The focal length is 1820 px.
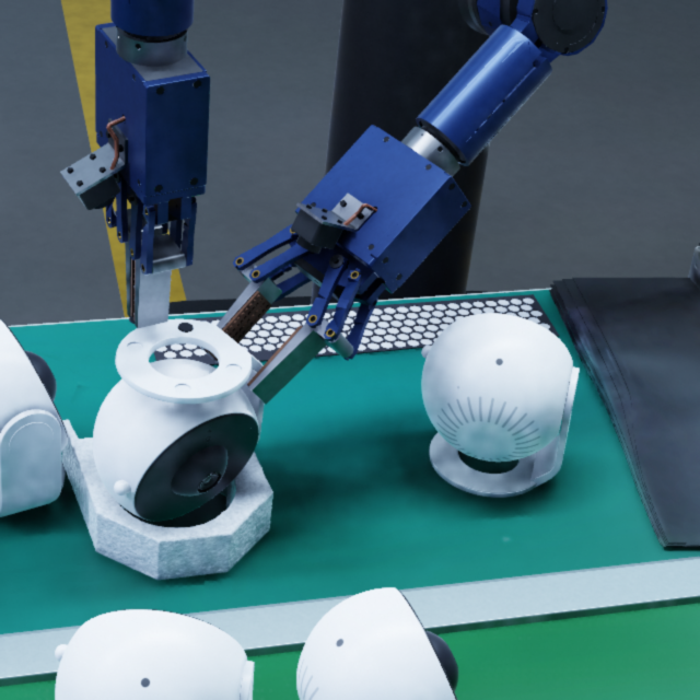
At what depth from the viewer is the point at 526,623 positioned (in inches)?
47.84

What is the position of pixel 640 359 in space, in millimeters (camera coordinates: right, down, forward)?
(234, 7, 1463)

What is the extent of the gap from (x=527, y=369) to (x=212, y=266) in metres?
1.688

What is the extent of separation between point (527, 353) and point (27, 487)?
0.354 meters

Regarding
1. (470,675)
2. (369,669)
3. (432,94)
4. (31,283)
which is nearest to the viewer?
(369,669)

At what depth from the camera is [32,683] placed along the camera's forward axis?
112.7 centimetres

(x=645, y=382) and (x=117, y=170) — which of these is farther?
(x=645, y=382)

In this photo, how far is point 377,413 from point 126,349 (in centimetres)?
27.2

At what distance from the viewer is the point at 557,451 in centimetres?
130.9

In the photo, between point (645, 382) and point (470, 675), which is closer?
point (470, 675)

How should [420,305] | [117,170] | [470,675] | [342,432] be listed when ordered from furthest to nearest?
[420,305] → [342,432] → [470,675] → [117,170]

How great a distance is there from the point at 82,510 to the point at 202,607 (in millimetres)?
121

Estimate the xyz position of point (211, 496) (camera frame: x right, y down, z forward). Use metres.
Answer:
(-0.095, 0.100, 1.243)

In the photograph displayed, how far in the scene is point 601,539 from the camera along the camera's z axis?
4.232ft

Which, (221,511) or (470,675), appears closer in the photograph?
(470,675)

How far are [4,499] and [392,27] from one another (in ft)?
2.107

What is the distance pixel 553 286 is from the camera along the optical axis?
154.8cm

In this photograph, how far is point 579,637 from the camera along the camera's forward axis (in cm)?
121.0

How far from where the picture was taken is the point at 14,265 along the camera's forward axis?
2853mm

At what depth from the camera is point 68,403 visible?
1361mm

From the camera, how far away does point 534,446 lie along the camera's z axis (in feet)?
4.225

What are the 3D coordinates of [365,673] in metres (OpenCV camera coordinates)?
(0.009, 0.179, 1.007)

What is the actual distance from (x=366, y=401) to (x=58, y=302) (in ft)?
4.786
